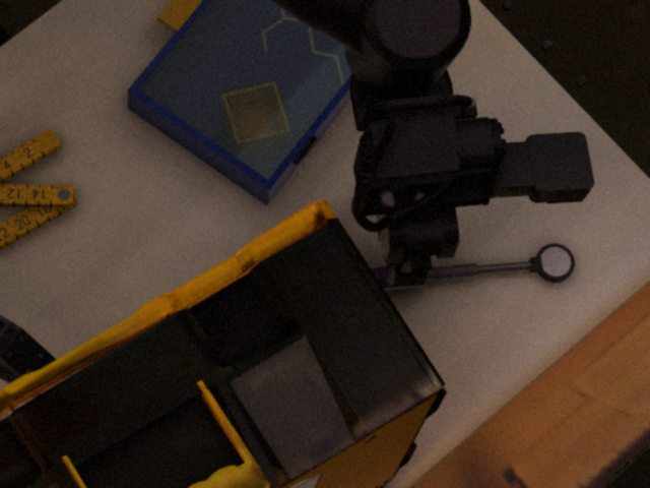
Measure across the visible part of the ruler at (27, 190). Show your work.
True size ≈ 6.8 cm
Endpoints: (6, 153), (46, 223)
Size in the image = √((46 − 6)² + (223 − 153)²) = 81 px
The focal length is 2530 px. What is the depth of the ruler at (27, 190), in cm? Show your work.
Depth = focal length × true size / size in the image = 2530 × 6.8 / 81 = 212.4 cm
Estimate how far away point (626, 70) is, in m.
2.836
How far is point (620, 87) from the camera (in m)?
2.828
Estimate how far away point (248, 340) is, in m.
1.724
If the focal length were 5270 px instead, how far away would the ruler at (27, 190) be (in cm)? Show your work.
Depth = focal length × true size / size in the image = 5270 × 6.8 / 81 = 442.4 cm
